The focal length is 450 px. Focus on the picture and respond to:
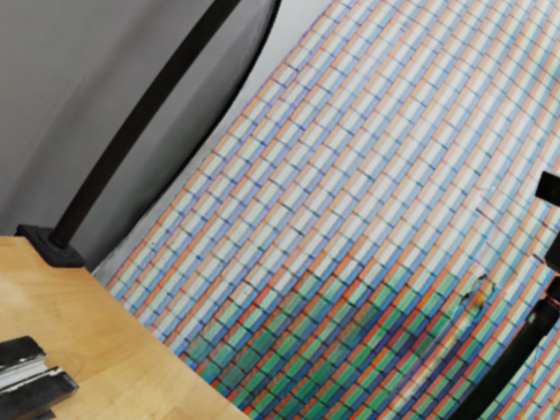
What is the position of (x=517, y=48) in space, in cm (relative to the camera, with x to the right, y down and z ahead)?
(50.8, -32.7, 80.4)

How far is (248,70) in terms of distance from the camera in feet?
3.10

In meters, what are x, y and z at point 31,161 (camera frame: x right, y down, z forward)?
(-0.377, -0.072, 0.602)

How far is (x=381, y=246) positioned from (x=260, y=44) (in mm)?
496

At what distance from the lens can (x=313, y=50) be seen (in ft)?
2.76

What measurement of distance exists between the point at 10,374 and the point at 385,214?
0.66 metres

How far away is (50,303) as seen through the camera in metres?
0.44

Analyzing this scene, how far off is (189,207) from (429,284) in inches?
18.51

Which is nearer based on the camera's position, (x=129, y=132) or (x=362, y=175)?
(x=129, y=132)

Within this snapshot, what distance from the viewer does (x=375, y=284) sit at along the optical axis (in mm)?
788

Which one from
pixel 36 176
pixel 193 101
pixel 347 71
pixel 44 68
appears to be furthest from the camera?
pixel 193 101

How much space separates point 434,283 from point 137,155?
619 mm

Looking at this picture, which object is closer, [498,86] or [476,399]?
[476,399]

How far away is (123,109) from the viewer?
2.351 feet

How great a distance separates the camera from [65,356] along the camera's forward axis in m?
0.39

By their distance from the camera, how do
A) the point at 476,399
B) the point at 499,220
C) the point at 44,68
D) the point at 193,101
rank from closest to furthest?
1. the point at 476,399
2. the point at 44,68
3. the point at 499,220
4. the point at 193,101

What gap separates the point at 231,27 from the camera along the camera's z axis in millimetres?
818

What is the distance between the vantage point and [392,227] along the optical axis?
796 mm

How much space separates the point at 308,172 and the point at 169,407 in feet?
1.66

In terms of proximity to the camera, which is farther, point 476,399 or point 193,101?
point 193,101

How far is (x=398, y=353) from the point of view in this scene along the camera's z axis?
0.77 meters

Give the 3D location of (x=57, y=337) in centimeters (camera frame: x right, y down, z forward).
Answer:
(-22.3, 13.3, 40.0)

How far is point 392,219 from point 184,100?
0.46 metres
